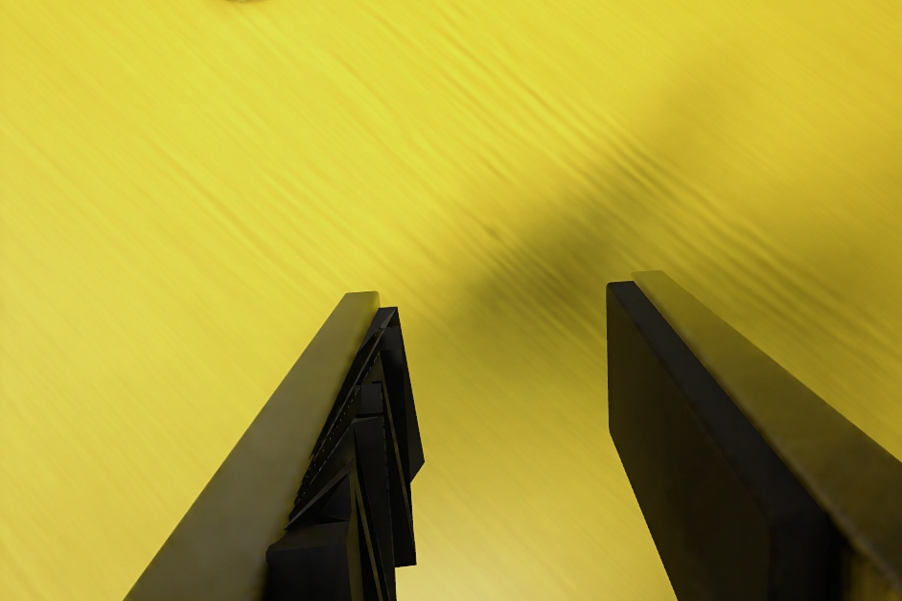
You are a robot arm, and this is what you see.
Prompt: Quick sanity check: is the spot at (129, 396) closer than 4 in to the end effector tips? (yes/no)
Response: No

Prompt: What is the lateral distance, with direction, from the gripper tips to the spot at (37, 260)? Give it in inches.
Response: left: 6.2

Prompt: Move the end effector until it points at the spot at (103, 406) — how far in each direction, sideways and vertical? Give it in inches.
Response: left: 5.0 and down: 2.9

